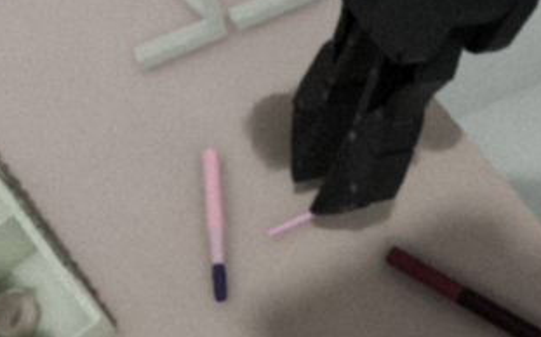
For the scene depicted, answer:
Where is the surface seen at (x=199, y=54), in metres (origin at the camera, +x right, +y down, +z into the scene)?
(-0.056, -0.089, 0.505)

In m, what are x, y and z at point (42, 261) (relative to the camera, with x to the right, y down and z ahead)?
(-0.150, 0.061, 0.417)

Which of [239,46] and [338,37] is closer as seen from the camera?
[338,37]

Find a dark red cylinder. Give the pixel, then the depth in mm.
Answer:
(421, 268), 373 mm

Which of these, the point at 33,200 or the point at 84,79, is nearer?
the point at 33,200

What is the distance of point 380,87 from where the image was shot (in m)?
0.31

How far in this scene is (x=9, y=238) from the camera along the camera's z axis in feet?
1.30

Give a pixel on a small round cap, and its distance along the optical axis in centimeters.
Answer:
(21,318), 38.4 centimeters

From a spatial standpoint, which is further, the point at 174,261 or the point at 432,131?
the point at 432,131

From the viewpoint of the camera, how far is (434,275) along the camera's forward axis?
1.214 feet

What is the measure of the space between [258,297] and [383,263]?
8.0cm

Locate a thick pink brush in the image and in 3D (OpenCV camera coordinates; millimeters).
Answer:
(213, 167), at (-39, 0, 432)

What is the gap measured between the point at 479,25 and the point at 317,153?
0.13 m

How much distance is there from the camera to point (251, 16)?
0.51 m

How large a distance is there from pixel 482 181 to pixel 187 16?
270 millimetres

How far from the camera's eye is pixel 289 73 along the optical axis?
483 mm

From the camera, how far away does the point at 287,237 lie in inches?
16.09

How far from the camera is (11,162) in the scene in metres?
0.47

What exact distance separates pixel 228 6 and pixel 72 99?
0.15 meters

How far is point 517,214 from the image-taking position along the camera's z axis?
398 millimetres
